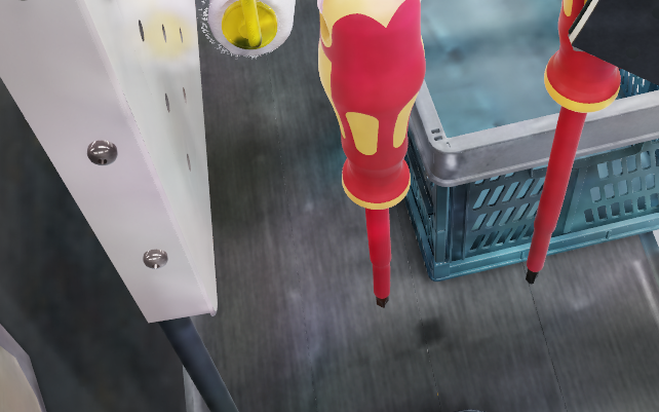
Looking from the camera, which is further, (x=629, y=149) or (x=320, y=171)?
(x=320, y=171)

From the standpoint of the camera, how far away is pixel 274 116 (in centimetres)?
69.5

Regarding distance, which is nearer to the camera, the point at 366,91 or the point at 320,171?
the point at 366,91

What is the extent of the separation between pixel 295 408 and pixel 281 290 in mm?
88

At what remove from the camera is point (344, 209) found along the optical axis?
63.9 centimetres

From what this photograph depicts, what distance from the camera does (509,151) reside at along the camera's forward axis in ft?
1.593

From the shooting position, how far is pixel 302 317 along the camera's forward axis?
59.1 centimetres

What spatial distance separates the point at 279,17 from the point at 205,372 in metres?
0.179

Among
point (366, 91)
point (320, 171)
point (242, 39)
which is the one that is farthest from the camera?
point (320, 171)

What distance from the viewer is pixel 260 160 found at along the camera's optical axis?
0.671m

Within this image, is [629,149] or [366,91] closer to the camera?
[366,91]

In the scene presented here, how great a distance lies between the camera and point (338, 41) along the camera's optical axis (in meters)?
0.232

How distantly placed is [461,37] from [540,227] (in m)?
0.407

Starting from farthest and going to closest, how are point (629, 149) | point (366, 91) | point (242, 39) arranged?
point (629, 149), point (242, 39), point (366, 91)

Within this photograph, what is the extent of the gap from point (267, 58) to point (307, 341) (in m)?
0.263

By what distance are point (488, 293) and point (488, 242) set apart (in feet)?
0.127

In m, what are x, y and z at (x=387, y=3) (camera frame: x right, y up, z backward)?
(0.015, 0.051, -0.221)

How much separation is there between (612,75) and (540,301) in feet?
1.103

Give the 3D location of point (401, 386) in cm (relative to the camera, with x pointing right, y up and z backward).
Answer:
(4.7, -11.8, -55.7)

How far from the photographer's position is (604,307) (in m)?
0.576

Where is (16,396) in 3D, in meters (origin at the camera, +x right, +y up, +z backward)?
(-0.089, -0.054, -0.250)

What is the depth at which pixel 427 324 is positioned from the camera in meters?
0.581

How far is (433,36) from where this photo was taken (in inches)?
28.54
